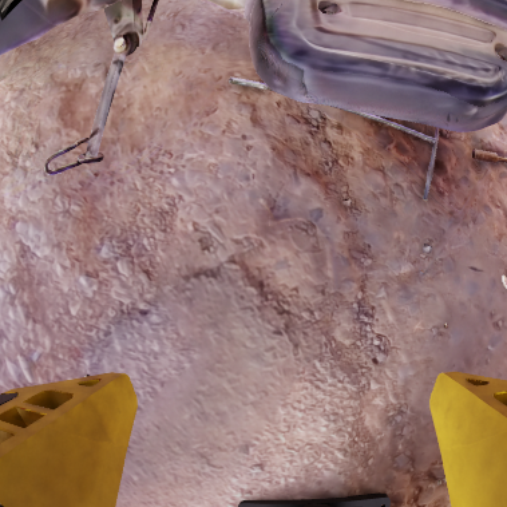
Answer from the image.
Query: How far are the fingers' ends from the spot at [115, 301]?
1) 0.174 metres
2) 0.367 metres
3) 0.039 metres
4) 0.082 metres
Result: 2
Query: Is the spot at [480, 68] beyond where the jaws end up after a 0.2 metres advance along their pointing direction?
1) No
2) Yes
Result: 1
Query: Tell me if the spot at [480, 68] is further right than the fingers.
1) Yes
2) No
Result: 1
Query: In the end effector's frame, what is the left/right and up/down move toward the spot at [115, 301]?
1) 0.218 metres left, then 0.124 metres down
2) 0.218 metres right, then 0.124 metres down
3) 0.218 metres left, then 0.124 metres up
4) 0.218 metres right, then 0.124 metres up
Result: 1
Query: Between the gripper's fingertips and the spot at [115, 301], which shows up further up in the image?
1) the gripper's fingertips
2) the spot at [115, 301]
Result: 2
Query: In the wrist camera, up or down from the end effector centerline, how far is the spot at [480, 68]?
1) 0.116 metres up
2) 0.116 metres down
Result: 1
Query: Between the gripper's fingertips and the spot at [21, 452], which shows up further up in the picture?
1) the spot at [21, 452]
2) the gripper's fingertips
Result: 2
